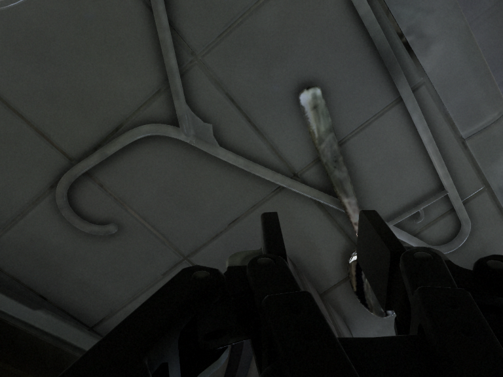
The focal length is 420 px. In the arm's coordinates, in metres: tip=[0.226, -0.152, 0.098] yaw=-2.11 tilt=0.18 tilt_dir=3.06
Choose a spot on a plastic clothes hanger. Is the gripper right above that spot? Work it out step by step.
Plastic clothes hanger: pixel (190, 133)
Where the gripper would land: (269, 118)
Error right in the picture ≈ -0.055 m
Error up in the picture ≈ -0.006 m
Picture right, in the arm's axes = (cos(yaw), sin(yaw)) = (cos(-2.11), sin(-2.11)) = (-0.513, -0.858)
Picture up, in the arm's axes = (-sin(yaw), cos(yaw)) = (0.858, -0.513)
Move = error right × picture right + error up × picture up = -0.055 × (-0.513, -0.858) + (-0.006) × (0.858, -0.513) = (0.023, 0.050) m
Target = tip + move = (0.226, -0.152) + (0.023, 0.050) = (0.249, -0.102) m
Length of the move = √(0.023² + 0.050²) = 0.055 m
Lined up (within 0.02 m)? 0.055 ≥ 0.02, so no
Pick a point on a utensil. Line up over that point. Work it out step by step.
Utensil: pixel (337, 169)
Where the gripper would land: (269, 118)
Error right in the picture ≈ 0.049 m
Error up in the picture ≈ -0.038 m
Picture right, in the arm's axes = (cos(yaw), sin(yaw)) = (cos(-2.11), sin(-2.11)) = (-0.513, -0.858)
Picture up, in the arm's axes = (-sin(yaw), cos(yaw)) = (0.858, -0.513)
Move = error right × picture right + error up × picture up = 0.049 × (-0.513, -0.858) + (-0.038) × (0.858, -0.513) = (-0.058, -0.023) m
Target = tip + move = (0.226, -0.152) + (-0.058, -0.023) = (0.168, -0.175) m
Length of the move = √((-0.058)² + (-0.023)²) = 0.062 m
Already lined up (within 0.02 m)? 0.062 ≥ 0.02, so no
